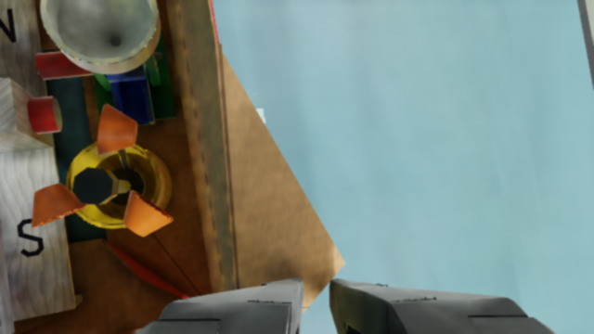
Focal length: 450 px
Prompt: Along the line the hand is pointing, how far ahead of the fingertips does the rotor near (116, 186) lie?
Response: 31mm in the pointing direction.

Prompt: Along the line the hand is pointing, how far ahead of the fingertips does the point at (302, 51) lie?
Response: 189mm in the pointing direction.

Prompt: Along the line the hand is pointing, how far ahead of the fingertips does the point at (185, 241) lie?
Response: 128mm in the pointing direction.

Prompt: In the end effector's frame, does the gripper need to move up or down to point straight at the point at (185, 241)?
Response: It's down.

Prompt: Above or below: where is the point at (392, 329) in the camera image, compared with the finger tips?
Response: The point at (392, 329) appears below the finger tips in the camera image.

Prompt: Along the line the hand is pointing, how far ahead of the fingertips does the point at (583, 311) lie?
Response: 188mm in the pointing direction.

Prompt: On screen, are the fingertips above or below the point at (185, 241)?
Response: The fingertips appear below the point at (185, 241) in the shot.

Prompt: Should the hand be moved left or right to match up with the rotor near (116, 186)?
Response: Going by the photo, left.

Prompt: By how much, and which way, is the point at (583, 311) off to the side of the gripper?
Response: It comes to 227mm to the right.

